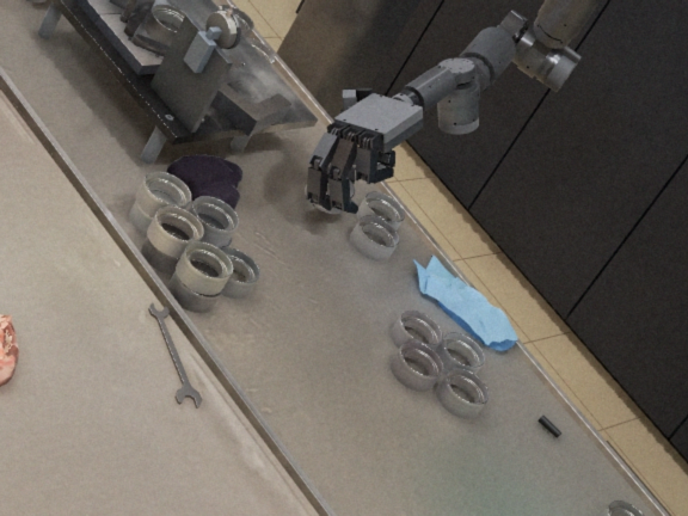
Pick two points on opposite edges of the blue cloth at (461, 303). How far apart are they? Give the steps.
Physical size: about 19.3 cm
Opposite edges: (415, 266), (513, 344)
Apparent size = sqrt((513 - 415)^2 + (344 - 266)^2) = 125 px
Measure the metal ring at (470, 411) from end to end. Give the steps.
Physical size: about 6.9 cm
Opposite edges: (443, 379), (482, 407)
Apparent size = sqrt((482 - 443)^2 + (407 - 379)^2) = 48 px
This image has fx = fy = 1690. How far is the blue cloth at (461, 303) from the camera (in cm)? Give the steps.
Distance = focal length * physical size / apparent size = 1690 * 19.3 / 125 = 260.9 cm
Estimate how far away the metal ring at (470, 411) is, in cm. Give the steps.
Distance = focal length * physical size / apparent size = 1690 * 6.9 / 48 = 242.9 cm
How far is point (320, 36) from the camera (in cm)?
309.2
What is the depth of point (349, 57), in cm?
308.6
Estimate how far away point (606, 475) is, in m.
2.484
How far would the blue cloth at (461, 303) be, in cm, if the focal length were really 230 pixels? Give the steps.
Distance = focal length * physical size / apparent size = 230 * 19.3 / 125 = 35.5 cm
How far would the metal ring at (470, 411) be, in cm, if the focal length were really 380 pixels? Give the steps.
Distance = focal length * physical size / apparent size = 380 * 6.9 / 48 = 54.6 cm
